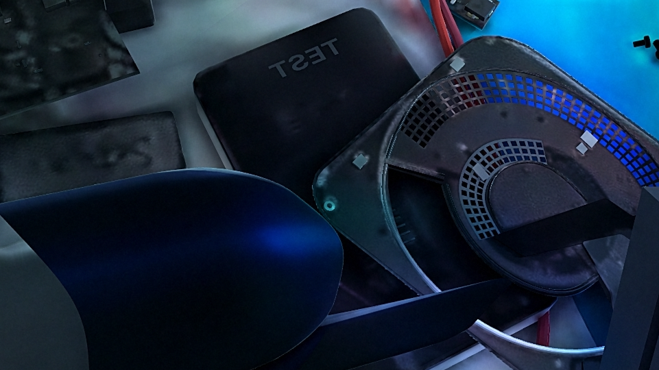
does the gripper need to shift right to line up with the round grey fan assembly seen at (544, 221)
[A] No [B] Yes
[B]
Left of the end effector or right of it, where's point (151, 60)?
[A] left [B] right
[A]
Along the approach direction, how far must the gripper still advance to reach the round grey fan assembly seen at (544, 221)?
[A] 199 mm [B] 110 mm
[A]
